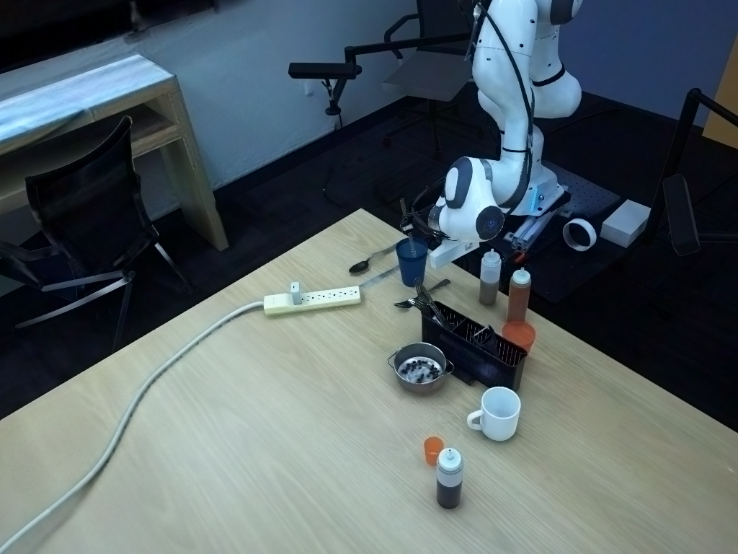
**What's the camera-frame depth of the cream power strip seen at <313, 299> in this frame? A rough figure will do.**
1.5 m

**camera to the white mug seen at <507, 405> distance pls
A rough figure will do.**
1.2 m

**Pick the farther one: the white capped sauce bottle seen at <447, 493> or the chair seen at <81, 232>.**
The chair

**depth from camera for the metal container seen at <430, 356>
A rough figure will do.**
1.4 m

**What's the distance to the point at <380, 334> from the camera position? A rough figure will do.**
1.4 m

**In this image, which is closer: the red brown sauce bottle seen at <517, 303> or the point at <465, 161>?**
The point at <465, 161>

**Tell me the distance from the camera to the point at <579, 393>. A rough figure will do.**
1.3 m

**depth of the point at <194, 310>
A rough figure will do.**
1.5 m

